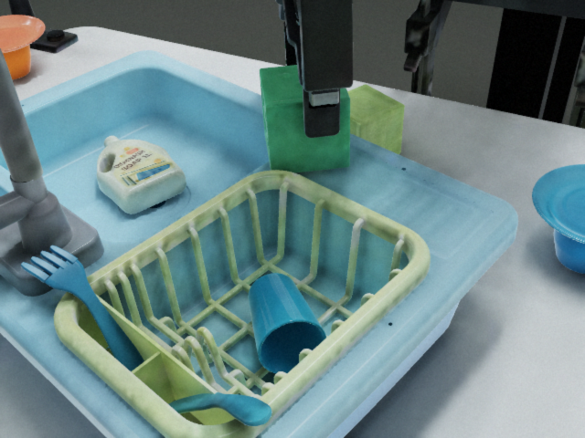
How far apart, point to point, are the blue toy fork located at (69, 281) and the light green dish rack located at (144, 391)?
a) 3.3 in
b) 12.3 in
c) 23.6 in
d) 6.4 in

a

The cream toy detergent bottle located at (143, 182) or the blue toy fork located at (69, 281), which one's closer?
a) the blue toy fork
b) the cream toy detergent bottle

a

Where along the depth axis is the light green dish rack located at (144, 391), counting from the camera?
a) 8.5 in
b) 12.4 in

b

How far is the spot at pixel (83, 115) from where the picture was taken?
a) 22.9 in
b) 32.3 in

a

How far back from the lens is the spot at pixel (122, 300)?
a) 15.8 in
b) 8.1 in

a

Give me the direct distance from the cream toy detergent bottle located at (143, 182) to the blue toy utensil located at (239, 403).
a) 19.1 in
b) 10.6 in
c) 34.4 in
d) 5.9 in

b

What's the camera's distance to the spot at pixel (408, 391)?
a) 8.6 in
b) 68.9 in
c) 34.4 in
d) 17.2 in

d

